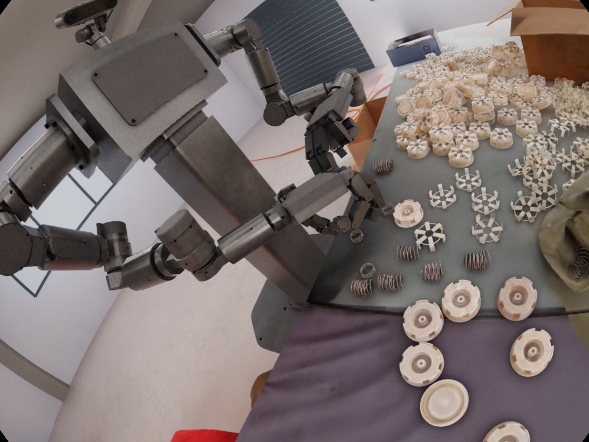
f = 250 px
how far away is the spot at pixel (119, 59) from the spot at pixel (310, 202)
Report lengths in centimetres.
44cm.
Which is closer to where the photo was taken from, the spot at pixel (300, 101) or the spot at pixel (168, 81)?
The spot at pixel (168, 81).
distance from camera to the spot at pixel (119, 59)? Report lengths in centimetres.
31cm.
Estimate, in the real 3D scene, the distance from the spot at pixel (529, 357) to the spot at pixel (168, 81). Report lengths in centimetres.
74cm.
